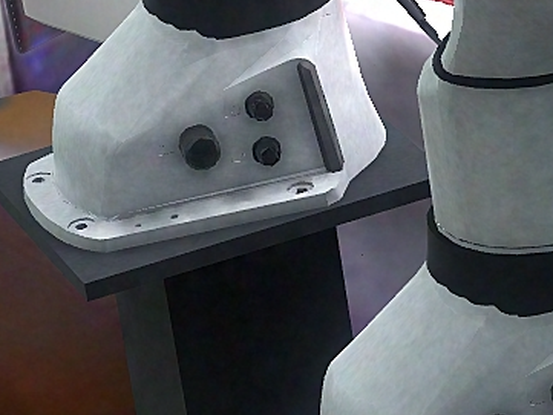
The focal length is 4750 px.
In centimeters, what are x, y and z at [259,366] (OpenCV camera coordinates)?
(-1.0, 9.8, 291.3)

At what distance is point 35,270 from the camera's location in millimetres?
3337

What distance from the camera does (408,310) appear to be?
2492mm

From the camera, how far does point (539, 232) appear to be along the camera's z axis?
95.92 inches

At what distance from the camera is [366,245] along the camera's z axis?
333.7 cm

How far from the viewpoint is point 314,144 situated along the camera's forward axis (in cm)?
285.7

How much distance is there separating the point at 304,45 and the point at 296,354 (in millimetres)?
204

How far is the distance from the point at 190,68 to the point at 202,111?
0.027m

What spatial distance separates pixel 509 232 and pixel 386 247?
2.936 ft

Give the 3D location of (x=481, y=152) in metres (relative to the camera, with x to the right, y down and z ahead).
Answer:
(0.104, -0.028, 2.423)

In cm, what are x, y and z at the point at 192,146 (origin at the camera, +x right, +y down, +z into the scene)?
(-5.0, -3.7, 284.0)

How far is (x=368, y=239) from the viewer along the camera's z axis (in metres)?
3.343

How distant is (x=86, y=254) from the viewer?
9.294 feet

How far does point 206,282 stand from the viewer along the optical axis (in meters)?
2.878

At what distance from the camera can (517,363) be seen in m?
2.452
